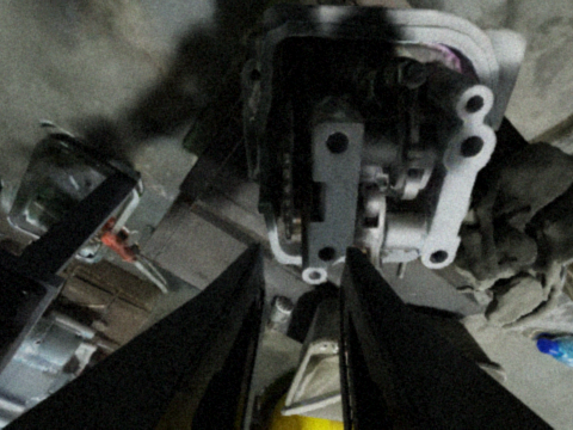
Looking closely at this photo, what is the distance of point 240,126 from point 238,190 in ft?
0.17

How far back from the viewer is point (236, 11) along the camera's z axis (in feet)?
1.50

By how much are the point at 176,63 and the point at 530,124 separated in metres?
0.60

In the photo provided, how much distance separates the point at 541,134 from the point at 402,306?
64.8 cm

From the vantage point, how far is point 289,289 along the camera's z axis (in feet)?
1.01

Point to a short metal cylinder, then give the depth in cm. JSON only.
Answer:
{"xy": [279, 312], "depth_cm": 30.0}

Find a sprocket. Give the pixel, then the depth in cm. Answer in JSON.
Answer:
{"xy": [287, 171], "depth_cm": 12.9}

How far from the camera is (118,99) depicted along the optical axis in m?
0.54

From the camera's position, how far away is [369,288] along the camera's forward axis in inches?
2.86

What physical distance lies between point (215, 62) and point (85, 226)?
0.31 metres

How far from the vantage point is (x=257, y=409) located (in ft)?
3.44

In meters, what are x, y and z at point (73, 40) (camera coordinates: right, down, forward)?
(-0.329, -0.271, 0.491)

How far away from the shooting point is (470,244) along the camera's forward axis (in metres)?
0.20

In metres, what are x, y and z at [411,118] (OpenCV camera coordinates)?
(0.047, -0.036, 0.117)

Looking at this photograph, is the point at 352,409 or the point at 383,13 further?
the point at 383,13

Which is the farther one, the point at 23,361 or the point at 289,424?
the point at 289,424

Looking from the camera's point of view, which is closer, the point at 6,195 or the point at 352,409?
the point at 352,409

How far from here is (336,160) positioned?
12.4 centimetres

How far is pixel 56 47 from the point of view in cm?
49.8

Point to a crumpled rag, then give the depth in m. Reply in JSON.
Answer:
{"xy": [548, 201], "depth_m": 0.211}
